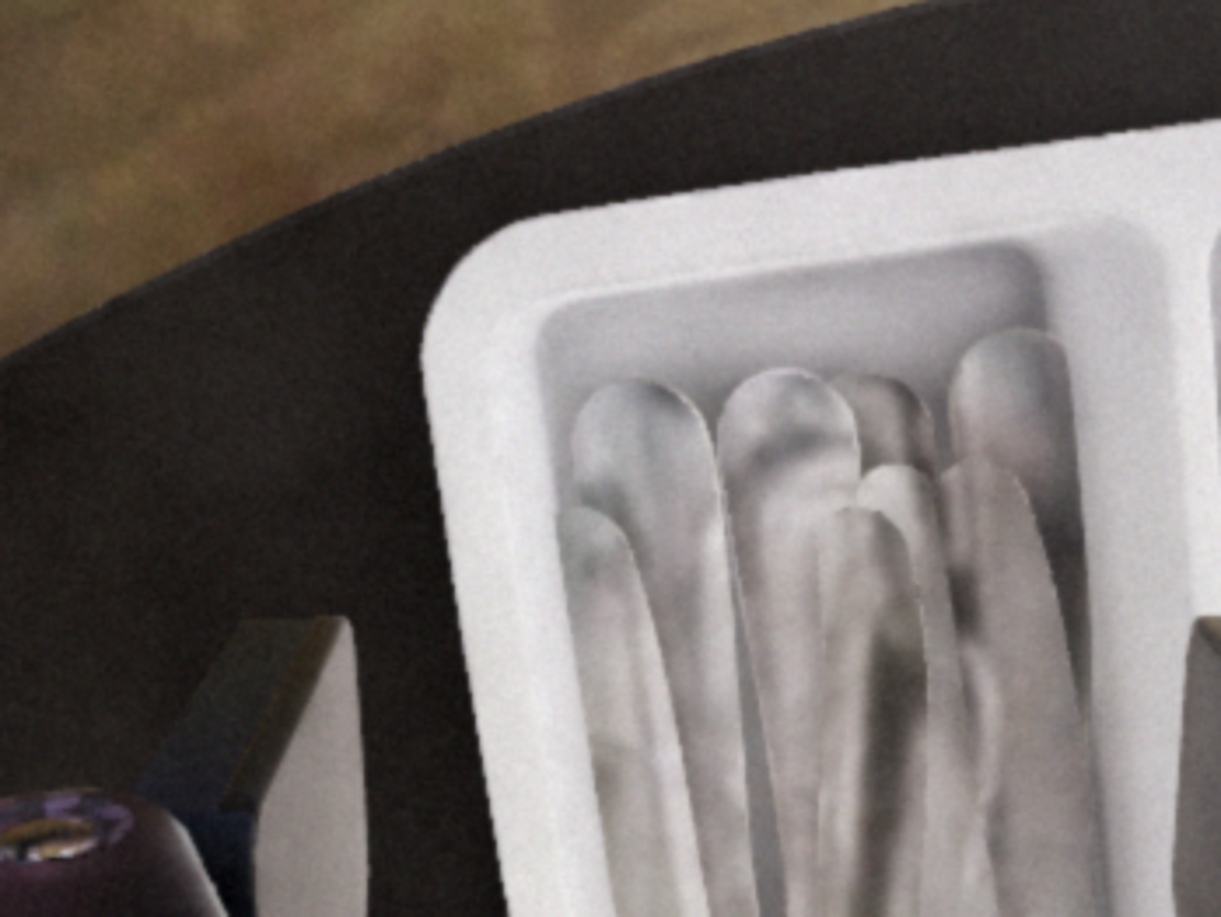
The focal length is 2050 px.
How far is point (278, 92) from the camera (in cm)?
100.1
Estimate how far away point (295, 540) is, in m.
0.313
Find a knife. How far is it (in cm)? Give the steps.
Position in the image: (1030, 743)
Endpoints: (986, 860), (1091, 845)
Size in pixels = √((1091 - 986)² + (860 - 845)²) = 106 px
True size ≈ 1.6 cm
Depth = focal length × true size / size in pixels = 2050 × 1.6 / 106 = 30.9 cm
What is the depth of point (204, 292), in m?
0.304
